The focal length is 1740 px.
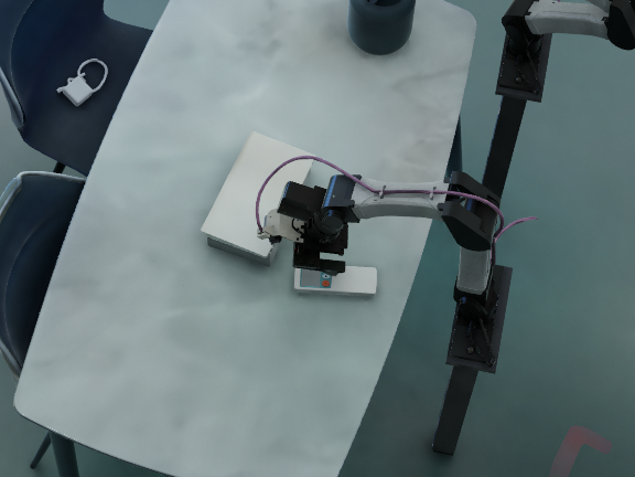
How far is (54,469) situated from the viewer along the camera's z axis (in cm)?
402.4

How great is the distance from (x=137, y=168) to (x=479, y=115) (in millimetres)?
1236

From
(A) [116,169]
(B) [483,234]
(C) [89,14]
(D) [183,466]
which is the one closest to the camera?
(B) [483,234]

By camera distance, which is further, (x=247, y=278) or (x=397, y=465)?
(x=397, y=465)

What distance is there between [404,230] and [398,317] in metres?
0.19

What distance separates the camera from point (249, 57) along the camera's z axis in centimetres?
367.0

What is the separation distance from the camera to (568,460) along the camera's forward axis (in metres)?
4.08

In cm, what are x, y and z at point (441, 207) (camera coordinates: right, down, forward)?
(21.4, -5.4, 300.2)

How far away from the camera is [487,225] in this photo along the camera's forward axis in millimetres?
3038

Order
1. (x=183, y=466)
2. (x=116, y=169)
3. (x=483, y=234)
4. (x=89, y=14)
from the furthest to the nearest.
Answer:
(x=89, y=14) → (x=116, y=169) → (x=183, y=466) → (x=483, y=234)

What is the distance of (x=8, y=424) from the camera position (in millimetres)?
4070

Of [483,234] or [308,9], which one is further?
[308,9]

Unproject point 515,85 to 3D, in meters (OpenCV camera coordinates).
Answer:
(0.412, -0.318, 3.621)

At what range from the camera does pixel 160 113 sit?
11.830 feet

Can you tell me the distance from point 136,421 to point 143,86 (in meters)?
0.74

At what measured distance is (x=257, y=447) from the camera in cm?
329.0

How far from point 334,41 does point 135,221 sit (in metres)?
0.59

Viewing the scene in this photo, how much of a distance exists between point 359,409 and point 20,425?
108.1 centimetres

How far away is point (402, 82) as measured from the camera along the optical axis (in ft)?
11.99

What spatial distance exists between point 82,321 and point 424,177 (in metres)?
0.76

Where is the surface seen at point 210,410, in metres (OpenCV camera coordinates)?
(-0.206, 0.328, 3.321)

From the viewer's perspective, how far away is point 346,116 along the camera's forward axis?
11.855ft
